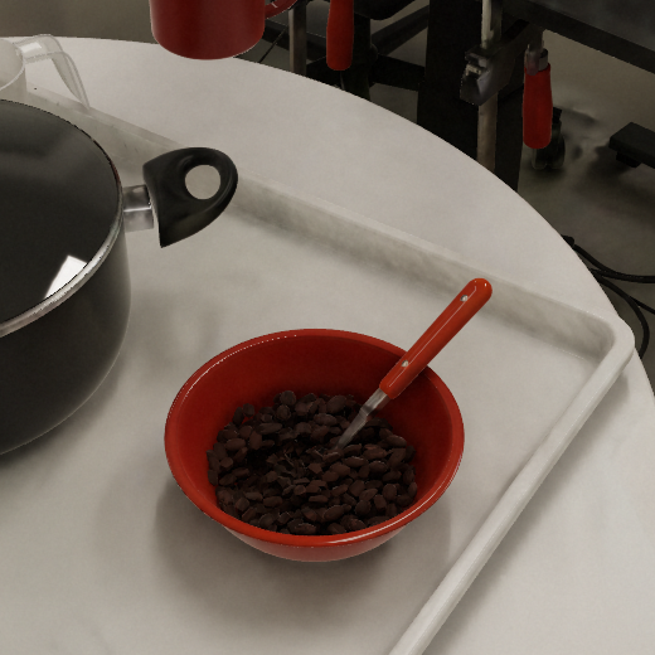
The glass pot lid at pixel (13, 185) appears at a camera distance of 799 mm.
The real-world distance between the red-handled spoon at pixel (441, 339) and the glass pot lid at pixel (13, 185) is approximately 264 mm.
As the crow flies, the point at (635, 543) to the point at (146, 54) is 608 mm.
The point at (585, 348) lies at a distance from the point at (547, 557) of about 164 mm.
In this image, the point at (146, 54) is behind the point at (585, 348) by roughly 276 mm.
